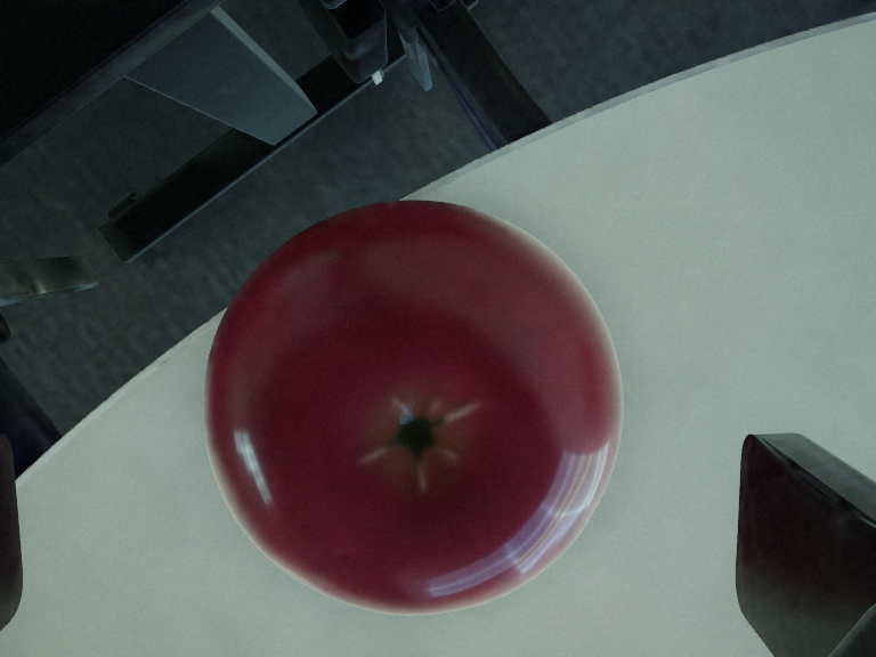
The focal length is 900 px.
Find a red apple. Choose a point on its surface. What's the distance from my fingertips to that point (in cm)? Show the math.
Where the fingertips would meet: pixel (382, 478), depth ≈ 12.1 cm
Red apple: pixel (454, 355), depth ≈ 13.8 cm
Forward = object depth - fingertip depth = 13.8 - 12.1 = 1.7 cm
Right of the fingertips ≈ 1.0 cm
Down from the fingertips ≈ -1.6 cm
Total distance = sqrt(forward^2 + right^2 + down^2) = sqrt(1.7^2 + 1.0^2 + (-1.6)^2) = 2.5 cm
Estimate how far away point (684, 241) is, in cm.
20.9
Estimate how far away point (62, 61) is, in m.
0.270
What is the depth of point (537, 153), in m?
0.206
